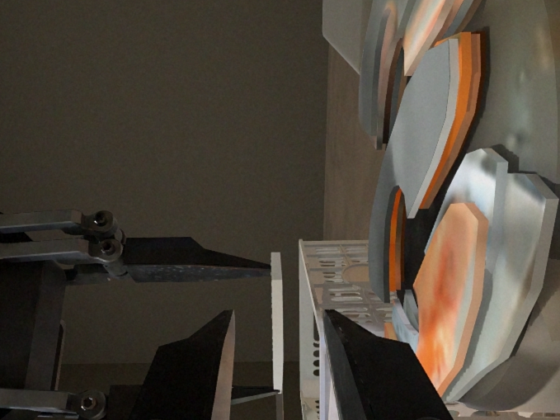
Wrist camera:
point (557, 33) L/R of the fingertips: Right
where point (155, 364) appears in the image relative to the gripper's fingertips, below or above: Below
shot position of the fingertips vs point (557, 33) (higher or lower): Lower
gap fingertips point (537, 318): 72 mm
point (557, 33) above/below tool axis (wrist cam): Up 71 mm
